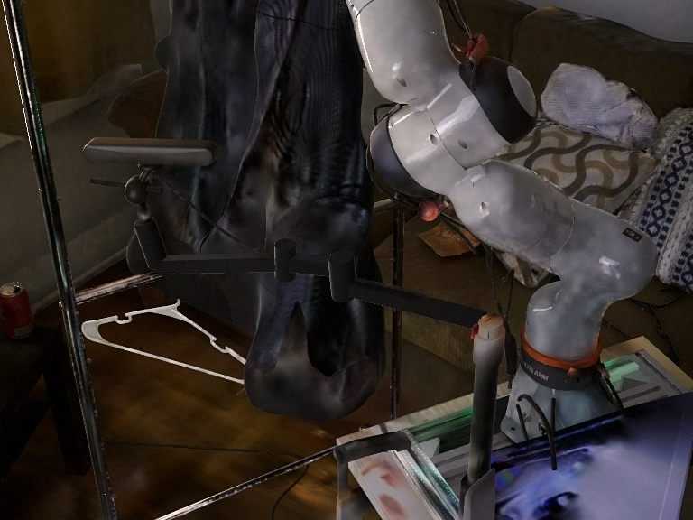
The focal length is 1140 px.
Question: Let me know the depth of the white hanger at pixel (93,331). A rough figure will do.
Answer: about 2.3 m

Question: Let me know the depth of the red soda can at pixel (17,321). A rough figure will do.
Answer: about 2.6 m

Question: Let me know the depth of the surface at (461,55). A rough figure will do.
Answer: about 3.2 m

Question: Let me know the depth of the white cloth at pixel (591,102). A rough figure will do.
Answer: about 2.9 m

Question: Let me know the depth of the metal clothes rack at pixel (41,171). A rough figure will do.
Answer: about 1.9 m

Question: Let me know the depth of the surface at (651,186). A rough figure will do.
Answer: about 2.8 m

